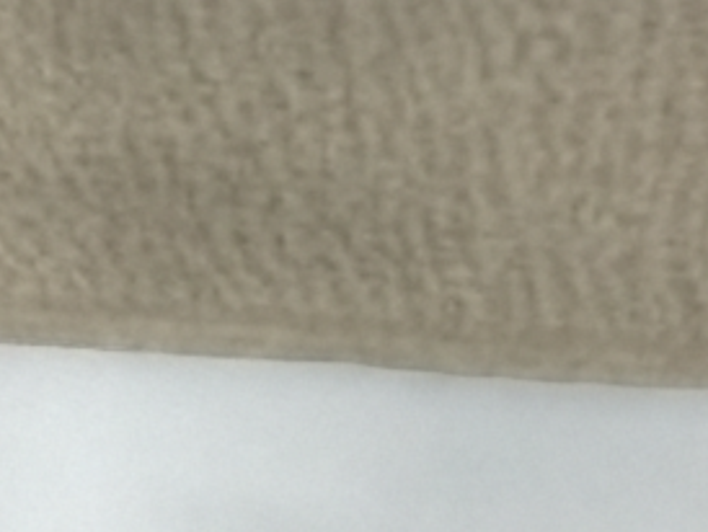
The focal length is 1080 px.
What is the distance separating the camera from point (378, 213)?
0.226m

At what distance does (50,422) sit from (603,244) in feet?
0.445

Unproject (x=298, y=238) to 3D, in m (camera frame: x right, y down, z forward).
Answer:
(-0.012, -0.005, 0.229)

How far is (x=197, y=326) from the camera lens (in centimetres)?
24.0

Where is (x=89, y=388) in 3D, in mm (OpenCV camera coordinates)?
(-62, 29, 253)

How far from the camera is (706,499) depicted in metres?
0.248

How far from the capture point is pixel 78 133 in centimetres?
22.6

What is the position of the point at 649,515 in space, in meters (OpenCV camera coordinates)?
(0.071, 0.060, 0.251)

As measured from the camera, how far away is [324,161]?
223 millimetres

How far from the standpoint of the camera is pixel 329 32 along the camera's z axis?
8.41 inches

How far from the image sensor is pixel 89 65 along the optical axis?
22.0cm

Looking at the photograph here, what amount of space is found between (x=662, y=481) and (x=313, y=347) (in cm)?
8.8

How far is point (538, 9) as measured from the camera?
20.8 centimetres

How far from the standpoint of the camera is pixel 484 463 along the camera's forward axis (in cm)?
25.0
